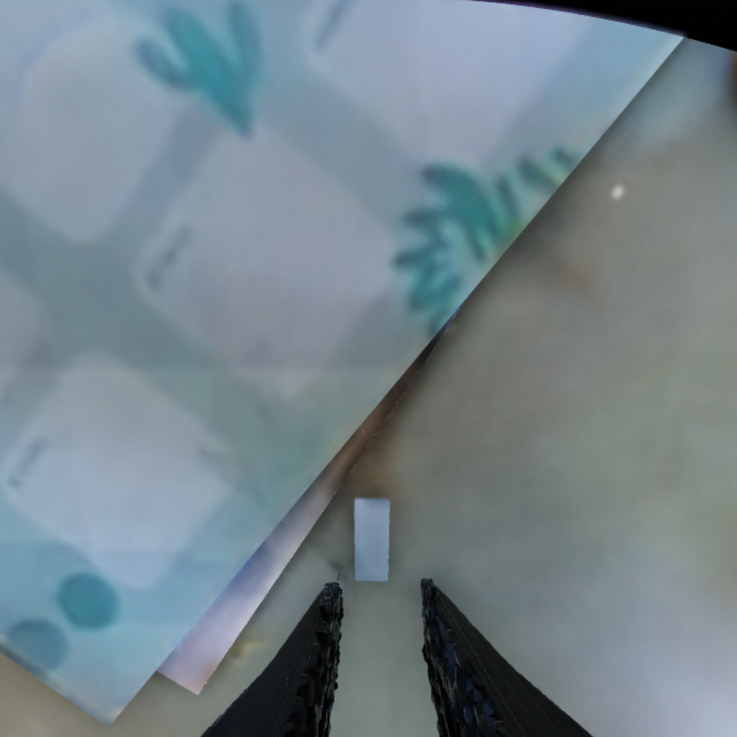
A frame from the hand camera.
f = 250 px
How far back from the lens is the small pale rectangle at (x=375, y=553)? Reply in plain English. From the lens, the small pale rectangle at (x=375, y=553) is about 8.5 centimetres away.
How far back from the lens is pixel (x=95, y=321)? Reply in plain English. From the lens, pixel (x=95, y=321) is about 7.6 centimetres away.
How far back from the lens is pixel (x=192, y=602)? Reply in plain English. From the lens, pixel (x=192, y=602) is about 7.6 centimetres away.
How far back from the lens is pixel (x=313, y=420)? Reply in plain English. From the lens, pixel (x=313, y=420) is about 7.5 centimetres away.
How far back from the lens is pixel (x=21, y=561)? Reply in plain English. From the lens, pixel (x=21, y=561) is about 7.7 centimetres away.
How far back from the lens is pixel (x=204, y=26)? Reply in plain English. From the lens, pixel (x=204, y=26) is about 7.6 centimetres away.
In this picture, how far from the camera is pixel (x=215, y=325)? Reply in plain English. The depth of pixel (x=215, y=325) is 7.6 centimetres.
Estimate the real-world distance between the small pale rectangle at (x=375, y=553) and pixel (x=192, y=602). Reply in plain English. distance from the small pale rectangle at (x=375, y=553) to pixel (x=192, y=602) is roughly 6.2 centimetres
